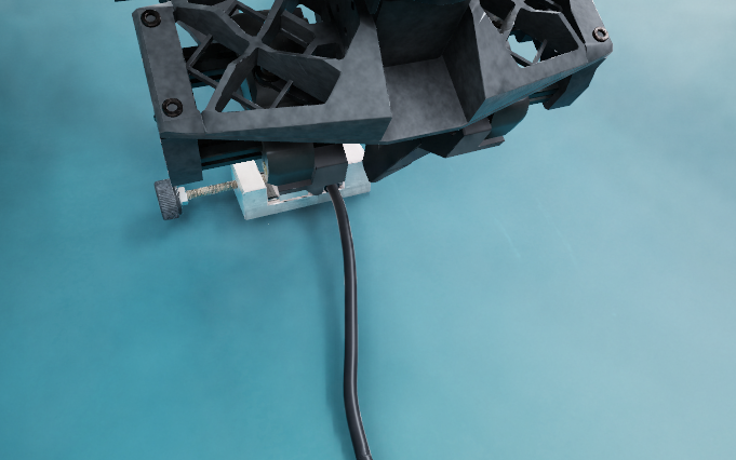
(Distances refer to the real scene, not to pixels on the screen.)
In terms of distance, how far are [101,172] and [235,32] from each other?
189mm

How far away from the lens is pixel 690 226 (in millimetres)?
323

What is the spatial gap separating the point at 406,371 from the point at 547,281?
82 mm

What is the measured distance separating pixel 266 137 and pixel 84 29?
1.133ft

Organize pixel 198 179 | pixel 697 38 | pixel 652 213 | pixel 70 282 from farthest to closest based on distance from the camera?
pixel 697 38 > pixel 652 213 > pixel 70 282 > pixel 198 179

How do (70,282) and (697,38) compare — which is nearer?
(70,282)

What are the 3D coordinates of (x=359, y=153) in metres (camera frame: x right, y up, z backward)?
(-0.004, 0.038, -0.324)

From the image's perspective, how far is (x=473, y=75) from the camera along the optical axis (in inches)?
7.47

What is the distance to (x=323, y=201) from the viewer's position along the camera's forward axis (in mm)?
328

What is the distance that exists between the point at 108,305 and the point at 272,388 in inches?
3.28

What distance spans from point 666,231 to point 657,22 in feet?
0.83

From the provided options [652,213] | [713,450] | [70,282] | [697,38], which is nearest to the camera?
[713,450]

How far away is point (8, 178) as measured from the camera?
33.8 cm

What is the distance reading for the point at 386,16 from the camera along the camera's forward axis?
0.571ft

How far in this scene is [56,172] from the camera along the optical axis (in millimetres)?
343

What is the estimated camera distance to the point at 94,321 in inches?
10.64

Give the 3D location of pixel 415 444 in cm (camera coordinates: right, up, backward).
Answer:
(1.7, -7.6, -23.2)

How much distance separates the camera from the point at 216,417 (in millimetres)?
239

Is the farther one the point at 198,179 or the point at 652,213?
the point at 652,213

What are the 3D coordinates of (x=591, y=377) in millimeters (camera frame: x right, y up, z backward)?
(88, -58, -255)

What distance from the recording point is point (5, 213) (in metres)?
0.32

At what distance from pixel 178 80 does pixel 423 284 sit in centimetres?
14.7

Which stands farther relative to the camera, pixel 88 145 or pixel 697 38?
pixel 697 38
